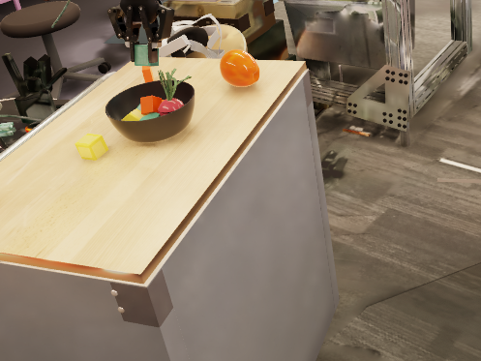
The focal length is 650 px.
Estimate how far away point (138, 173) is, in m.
1.140
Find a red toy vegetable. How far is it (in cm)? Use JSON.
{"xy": [165, 107], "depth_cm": 122.6}
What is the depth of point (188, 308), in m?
1.027
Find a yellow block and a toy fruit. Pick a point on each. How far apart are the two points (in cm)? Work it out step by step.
Yellow block: at (94, 150), depth ≈ 119.5 cm
Toy fruit: at (246, 75), depth ≈ 135.4 cm
Gap in the image plane ≈ 30.2 cm
Depth gap = 135.4 - 119.5 = 15.9 cm
Distance = √(gap in the image plane² + depth gap²) = √(30.2² + 15.9²) = 34.1 cm
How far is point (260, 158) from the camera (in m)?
1.262
